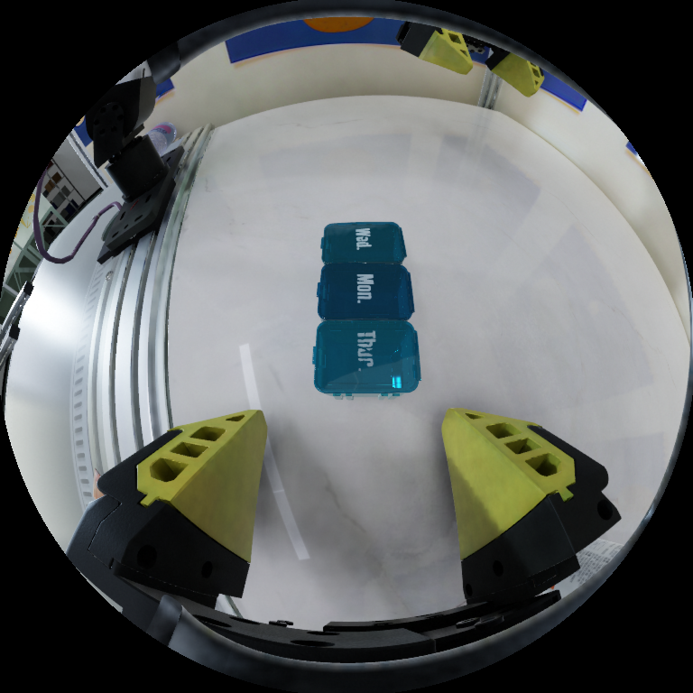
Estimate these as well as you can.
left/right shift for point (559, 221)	21.7 cm to the right
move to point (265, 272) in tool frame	5.4 cm to the left, 4.8 cm up, 7.0 cm forward
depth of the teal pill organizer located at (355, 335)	9.2 cm
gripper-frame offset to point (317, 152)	3.6 cm to the left, 16.1 cm up, 19.5 cm forward
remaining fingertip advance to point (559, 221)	13.0 cm
